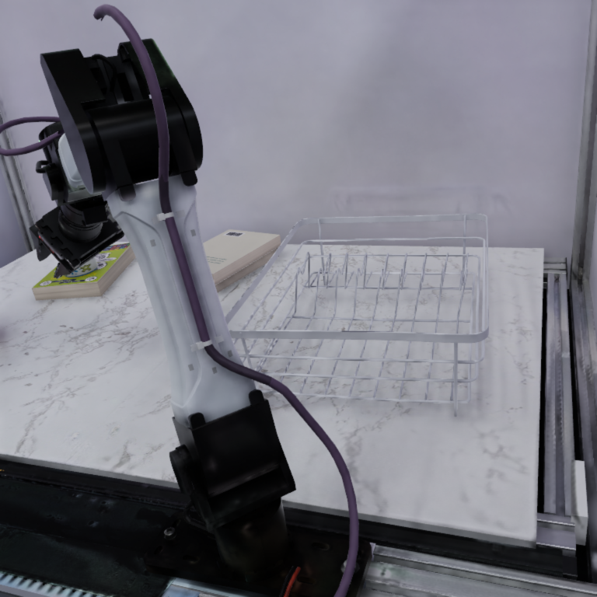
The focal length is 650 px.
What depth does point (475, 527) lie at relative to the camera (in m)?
0.59

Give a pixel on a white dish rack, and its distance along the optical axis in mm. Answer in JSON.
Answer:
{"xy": [371, 334], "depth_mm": 703}

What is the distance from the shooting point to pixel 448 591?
0.53 m

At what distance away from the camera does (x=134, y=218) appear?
19.43 inches

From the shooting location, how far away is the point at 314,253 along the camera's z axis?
1269 mm

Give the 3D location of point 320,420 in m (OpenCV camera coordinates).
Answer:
(0.026, 0.145, 0.767)

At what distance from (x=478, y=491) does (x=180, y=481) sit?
0.29 meters

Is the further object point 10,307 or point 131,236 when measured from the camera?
point 10,307

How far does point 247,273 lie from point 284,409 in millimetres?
452

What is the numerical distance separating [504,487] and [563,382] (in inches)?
9.21

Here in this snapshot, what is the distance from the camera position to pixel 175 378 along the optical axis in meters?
0.53

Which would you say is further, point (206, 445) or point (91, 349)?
point (91, 349)

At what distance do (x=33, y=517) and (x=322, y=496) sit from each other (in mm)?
300

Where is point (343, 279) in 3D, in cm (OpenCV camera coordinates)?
(7.9, -3.3, 113.7)

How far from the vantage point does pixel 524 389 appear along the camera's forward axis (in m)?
0.78

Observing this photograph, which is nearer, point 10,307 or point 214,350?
point 214,350

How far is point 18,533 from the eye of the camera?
0.65m

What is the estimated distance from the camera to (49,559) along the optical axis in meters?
0.61
